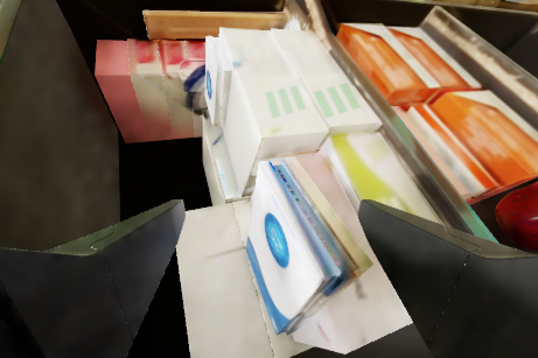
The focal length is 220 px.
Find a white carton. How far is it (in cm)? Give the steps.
Location: (214, 304)
Edges: (184, 305), (256, 292)
Apparent span = √((256 − 184)² + (305 − 292)²) = 73 px
Actual span ≈ 7.6 cm
Distance from the camera = focal length × actual span ÷ apparent span = 220 × 7.6 ÷ 73 = 22.9 cm
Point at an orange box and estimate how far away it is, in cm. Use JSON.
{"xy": [495, 125], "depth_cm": 34.6}
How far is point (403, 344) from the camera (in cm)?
19.2
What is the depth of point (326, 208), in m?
0.136
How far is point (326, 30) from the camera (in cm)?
30.3
